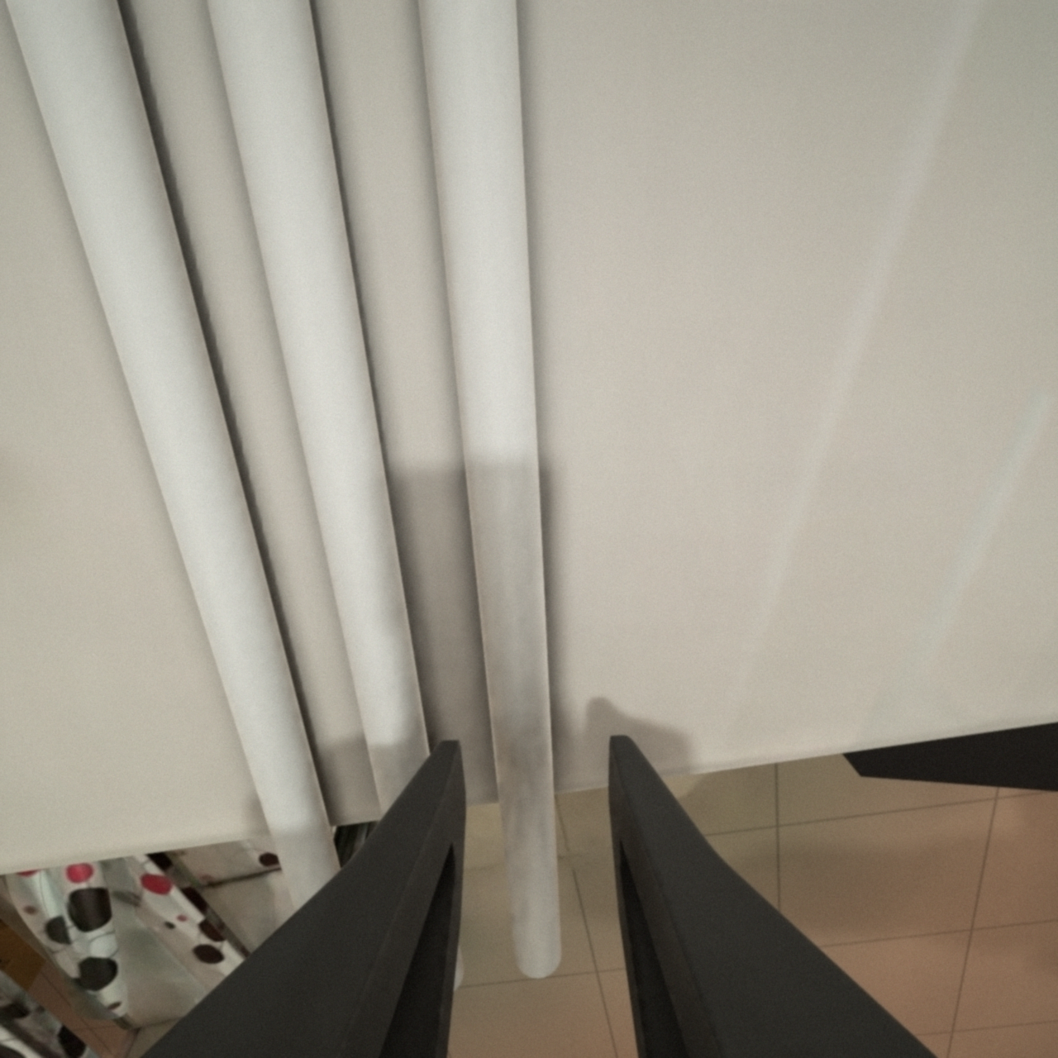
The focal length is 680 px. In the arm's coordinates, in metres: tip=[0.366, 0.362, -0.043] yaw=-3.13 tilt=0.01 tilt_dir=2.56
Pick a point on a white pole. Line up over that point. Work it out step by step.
White pole: pixel (99, 153)
Going straight down, the gripper lands at: (535, 721)
Gap right in the image ≈ -0.046 m
Gap up in the image ≈ 0.089 m
Image right, in the arm's axes = (cos(yaw), sin(yaw)) = (cos(-3.13), sin(-3.13)) = (-1.000, -0.012)
Image up, in the arm's axes = (-sin(yaw), cos(yaw)) = (0.012, -1.000)
Move = gap right × image right + gap up × image up = -0.046 × (-1.000, -0.012) + 0.089 × (0.012, -1.000) = (0.047, -0.088) m
Goal = tip + move = (0.366, 0.362) + (0.047, -0.088) = (0.413, 0.274) m
Distance to move = √(0.047² + (-0.088)²) = 0.100 m
Already lined up (within 0.02 m)? 0.100 ≥ 0.02, so no
